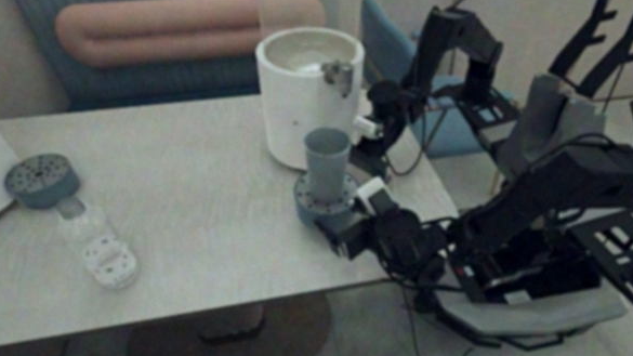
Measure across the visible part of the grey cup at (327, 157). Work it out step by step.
True span ≈ 12.6 cm
Edges: (327, 126), (327, 202)
Span in pixels = 202 − 126 = 76 px
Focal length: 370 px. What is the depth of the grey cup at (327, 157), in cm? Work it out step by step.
Depth = focal length × true span ÷ span in pixels = 370 × 12.6 ÷ 76 = 61.3 cm
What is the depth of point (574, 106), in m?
0.696
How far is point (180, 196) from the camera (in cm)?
77.2
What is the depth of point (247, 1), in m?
1.427
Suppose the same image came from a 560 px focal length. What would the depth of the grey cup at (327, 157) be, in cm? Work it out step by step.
Depth = focal length × true span ÷ span in pixels = 560 × 12.6 ÷ 76 = 92.8 cm
